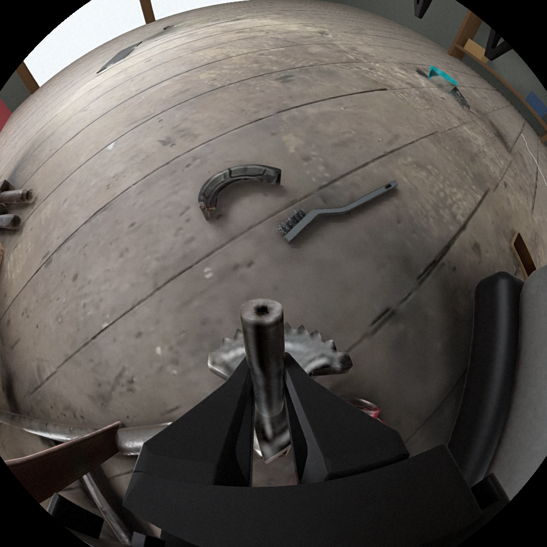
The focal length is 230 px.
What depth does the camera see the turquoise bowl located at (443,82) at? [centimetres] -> It's roughly 44.0 centimetres from the lens.
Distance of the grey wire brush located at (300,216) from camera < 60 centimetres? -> Yes
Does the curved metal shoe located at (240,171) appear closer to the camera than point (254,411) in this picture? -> No
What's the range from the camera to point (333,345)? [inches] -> The depth is 5.7 inches.
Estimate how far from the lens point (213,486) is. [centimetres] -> Somewhere near 2.8 centimetres.
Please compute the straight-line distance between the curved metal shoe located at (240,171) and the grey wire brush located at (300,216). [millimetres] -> My estimate is 97 millimetres.
